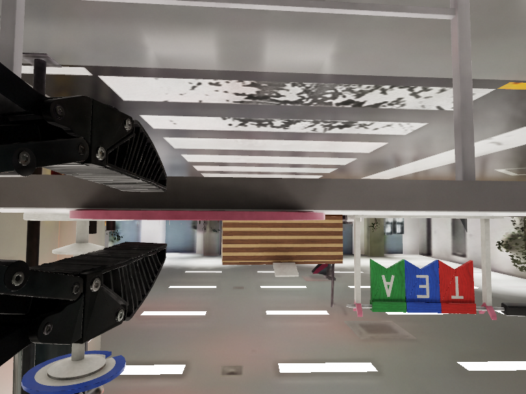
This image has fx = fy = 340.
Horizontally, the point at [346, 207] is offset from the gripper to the right.
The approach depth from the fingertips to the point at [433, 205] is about 9cm.
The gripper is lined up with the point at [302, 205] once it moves 9cm right and 1cm up.
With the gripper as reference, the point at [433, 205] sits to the right.
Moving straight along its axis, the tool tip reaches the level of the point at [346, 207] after 7cm.
